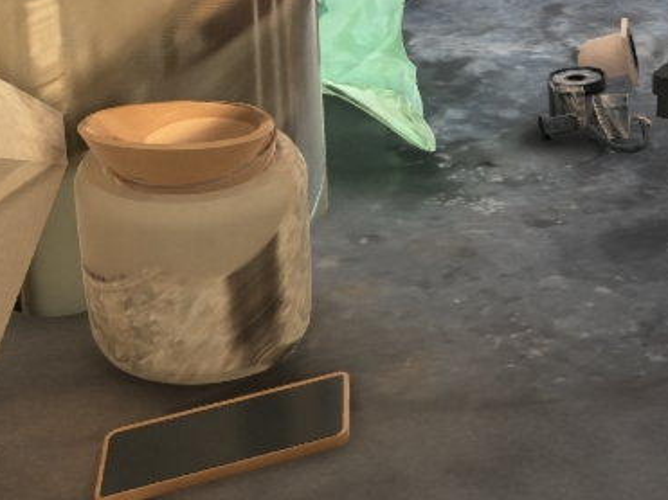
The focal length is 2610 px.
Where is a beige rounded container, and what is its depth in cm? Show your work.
Location: (236, 270)
Opposite edges: (83, 273), (311, 249)
Size in pixels = √((311 − 83)² + (273 − 249)²) = 229 px
True size ≈ 13.9 cm
Distance from the camera = focal length × true size ÷ size in pixels = 2610 × 13.9 ÷ 229 = 158.4 cm
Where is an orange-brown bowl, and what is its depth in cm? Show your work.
Location: (161, 160)
Opposite edges: (86, 142), (262, 142)
Size in pixels = 262 − 86 = 176 px
True size ≈ 10.4 cm
Distance from the camera = focal length × true size ÷ size in pixels = 2610 × 10.4 ÷ 176 = 154.2 cm
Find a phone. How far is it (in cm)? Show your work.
Location: (139, 466)
Opposite edges: (99, 471), (348, 407)
Size in pixels = √((348 − 99)² + (471 − 407)²) = 257 px
True size ≈ 15.3 cm
Distance from the camera = focal length × true size ÷ size in pixels = 2610 × 15.3 ÷ 257 = 155.4 cm
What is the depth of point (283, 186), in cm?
155.4
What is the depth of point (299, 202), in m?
1.57
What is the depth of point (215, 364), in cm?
156.4
